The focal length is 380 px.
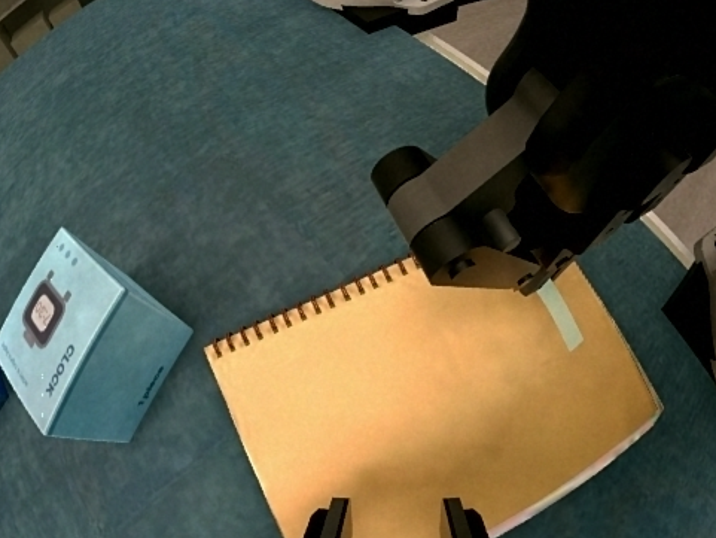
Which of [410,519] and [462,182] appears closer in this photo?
[462,182]

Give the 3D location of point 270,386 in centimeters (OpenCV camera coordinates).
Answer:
(-4.5, 5.9, 18.6)

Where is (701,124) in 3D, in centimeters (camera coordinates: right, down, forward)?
(7.5, -3.2, 5.5)

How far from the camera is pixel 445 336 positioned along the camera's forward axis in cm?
18.8

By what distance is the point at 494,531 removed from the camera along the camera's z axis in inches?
5.78

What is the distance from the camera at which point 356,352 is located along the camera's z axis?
0.189 metres

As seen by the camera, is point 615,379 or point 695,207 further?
point 695,207

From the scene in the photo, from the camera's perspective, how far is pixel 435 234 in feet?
0.202

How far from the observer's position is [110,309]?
0.467 ft

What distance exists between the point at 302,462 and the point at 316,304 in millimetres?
81

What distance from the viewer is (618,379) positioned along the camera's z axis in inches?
6.58

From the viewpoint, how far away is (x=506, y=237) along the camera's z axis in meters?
0.067

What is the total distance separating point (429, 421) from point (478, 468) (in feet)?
0.113

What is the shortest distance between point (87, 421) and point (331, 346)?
13.4 centimetres

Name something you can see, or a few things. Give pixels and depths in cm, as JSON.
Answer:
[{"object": "pale green strip", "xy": [558, 309], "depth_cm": 13.9}, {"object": "light blue box", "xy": [119, 342], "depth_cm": 15.4}]

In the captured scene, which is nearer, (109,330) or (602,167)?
(602,167)

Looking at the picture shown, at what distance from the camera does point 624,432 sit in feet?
0.509

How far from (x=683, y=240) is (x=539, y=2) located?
141.8cm
